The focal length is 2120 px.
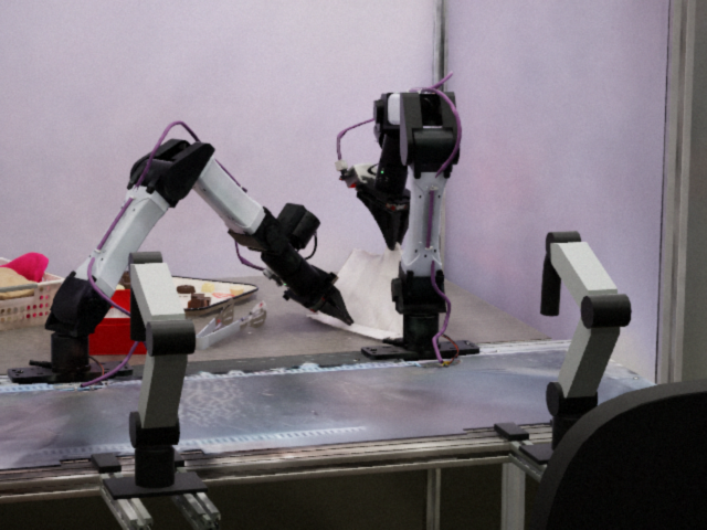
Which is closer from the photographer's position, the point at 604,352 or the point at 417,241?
the point at 604,352

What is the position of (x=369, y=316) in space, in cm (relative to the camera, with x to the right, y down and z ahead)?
(2.9, 9.4, 386.9)

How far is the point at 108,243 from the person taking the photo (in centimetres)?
351.3

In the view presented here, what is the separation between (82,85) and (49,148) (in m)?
0.14

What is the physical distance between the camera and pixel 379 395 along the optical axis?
11.129 ft

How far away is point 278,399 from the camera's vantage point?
3366 mm

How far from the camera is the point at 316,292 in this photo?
3.82m

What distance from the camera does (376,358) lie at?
362.4 cm

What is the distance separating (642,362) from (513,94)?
0.72m

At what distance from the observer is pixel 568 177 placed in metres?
3.83

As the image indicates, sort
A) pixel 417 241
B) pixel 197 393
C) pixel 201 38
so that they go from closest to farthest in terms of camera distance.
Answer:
pixel 197 393
pixel 417 241
pixel 201 38

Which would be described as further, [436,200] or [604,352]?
[436,200]

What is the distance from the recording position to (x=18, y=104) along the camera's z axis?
4.19 m

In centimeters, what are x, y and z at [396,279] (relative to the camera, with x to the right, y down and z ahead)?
(7.3, 2.6, 366.8)

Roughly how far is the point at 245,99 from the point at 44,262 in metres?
0.61

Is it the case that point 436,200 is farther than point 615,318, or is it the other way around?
point 436,200

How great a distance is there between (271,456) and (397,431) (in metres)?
0.23

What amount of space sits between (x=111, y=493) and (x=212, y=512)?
156 millimetres

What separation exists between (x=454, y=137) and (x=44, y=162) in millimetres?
1038

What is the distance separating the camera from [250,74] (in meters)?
4.32

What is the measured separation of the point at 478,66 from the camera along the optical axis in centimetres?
423.4

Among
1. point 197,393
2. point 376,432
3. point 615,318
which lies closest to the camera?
point 615,318

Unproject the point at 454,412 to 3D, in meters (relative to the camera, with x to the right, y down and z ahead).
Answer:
(0.157, 0.229, 3.297)
